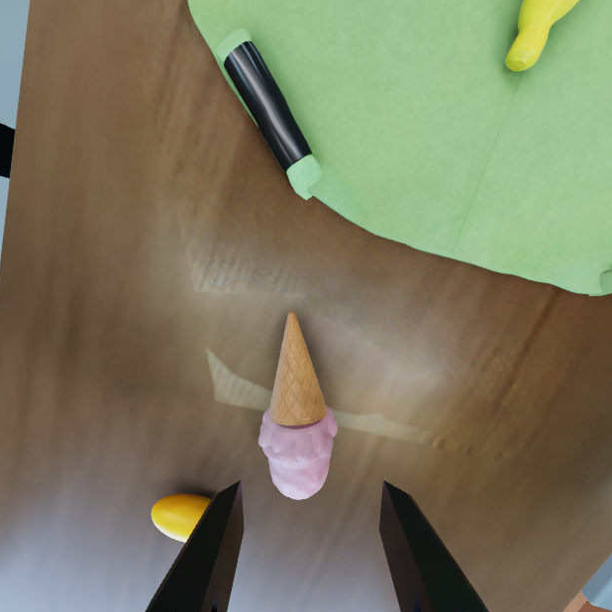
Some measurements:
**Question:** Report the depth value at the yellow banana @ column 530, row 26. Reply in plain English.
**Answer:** I'd estimate 10.0 cm.

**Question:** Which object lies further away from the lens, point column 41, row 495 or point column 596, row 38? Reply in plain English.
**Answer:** Point column 41, row 495 is further.

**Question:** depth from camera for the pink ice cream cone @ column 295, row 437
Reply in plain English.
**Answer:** Estimated at 11.1 cm.

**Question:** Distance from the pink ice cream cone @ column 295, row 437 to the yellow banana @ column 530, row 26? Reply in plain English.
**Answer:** Close to 20.6 cm.

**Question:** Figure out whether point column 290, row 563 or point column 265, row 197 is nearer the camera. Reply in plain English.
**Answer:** Point column 265, row 197, it seems.

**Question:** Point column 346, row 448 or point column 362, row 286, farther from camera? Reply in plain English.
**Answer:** Farther: point column 346, row 448

